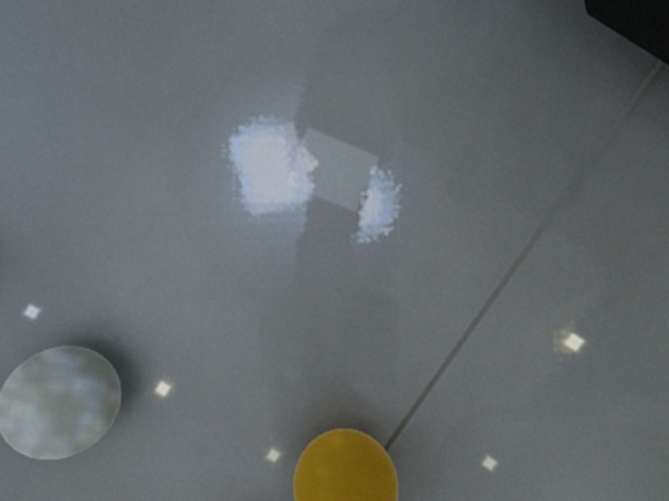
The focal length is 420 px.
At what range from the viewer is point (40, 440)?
13.6 cm

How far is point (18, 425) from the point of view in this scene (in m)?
0.13

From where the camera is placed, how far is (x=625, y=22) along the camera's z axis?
0.425 feet

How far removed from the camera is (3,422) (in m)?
0.14

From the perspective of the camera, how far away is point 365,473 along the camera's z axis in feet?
0.49

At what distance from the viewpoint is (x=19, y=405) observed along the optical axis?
0.443 ft

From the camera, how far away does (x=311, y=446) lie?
0.534ft

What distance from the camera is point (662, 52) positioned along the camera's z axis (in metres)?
0.13

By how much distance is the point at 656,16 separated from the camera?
0.401 ft
